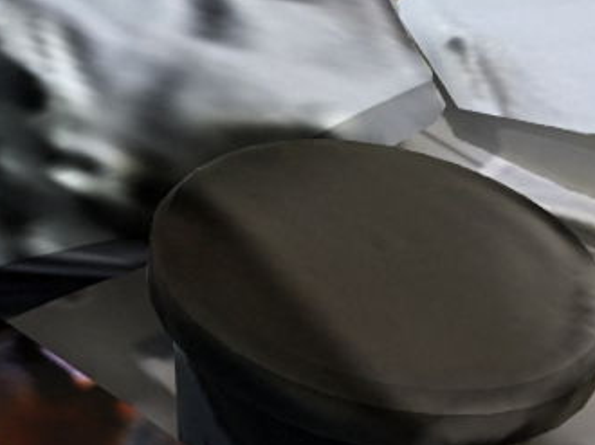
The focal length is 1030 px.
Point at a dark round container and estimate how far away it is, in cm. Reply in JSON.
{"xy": [334, 352], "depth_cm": 12.0}
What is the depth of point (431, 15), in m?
0.316
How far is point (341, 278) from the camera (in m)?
0.133
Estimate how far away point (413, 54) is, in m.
0.208
